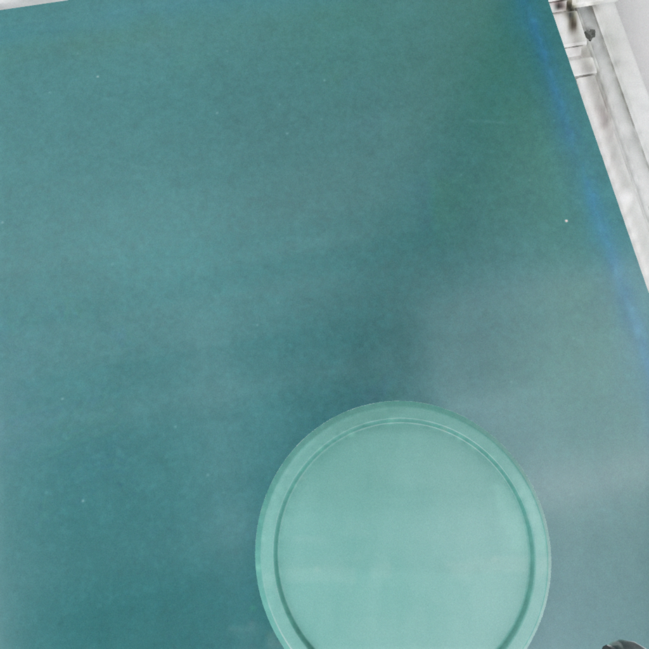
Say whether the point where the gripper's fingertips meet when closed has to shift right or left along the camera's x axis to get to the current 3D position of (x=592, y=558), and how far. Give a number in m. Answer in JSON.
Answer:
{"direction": "right", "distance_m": 0.118}

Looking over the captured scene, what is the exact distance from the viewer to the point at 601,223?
0.282m

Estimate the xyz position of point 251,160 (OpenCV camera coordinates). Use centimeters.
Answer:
(-3.6, -8.1, 28.7)

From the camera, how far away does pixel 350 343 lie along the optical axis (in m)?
0.268

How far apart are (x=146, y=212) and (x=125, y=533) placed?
14.7cm

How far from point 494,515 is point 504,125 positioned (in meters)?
0.213

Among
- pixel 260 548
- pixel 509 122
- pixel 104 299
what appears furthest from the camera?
pixel 509 122

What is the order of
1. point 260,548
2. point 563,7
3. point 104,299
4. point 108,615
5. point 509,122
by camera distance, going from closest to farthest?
point 260,548 → point 108,615 → point 104,299 → point 509,122 → point 563,7

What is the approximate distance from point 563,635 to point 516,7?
0.305 m

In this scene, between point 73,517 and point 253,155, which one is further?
point 253,155

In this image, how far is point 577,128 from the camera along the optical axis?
0.294m

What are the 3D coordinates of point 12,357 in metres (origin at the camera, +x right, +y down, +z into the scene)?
(-0.142, 0.015, 0.264)

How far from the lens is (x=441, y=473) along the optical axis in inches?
5.97

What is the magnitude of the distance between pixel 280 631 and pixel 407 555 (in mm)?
36

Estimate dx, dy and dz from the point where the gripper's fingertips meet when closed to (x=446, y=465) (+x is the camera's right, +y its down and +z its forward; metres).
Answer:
(0.036, -0.015, 0.062)

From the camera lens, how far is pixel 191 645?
239 mm

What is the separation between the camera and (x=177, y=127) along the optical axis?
0.291 meters

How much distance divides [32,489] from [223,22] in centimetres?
24.7

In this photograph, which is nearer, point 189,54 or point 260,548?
point 260,548

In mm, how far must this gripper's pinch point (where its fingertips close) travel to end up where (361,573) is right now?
58

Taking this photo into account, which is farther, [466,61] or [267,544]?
[466,61]

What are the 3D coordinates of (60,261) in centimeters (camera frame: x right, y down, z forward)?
(-12.5, -3.0, 27.4)

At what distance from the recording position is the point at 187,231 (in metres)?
0.279

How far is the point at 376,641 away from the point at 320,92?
9.84 inches

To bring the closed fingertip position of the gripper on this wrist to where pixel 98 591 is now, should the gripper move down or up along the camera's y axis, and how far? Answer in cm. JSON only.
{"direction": "down", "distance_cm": 6.0}

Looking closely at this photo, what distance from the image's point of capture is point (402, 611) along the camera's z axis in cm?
14.4

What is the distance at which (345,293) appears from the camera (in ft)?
0.895
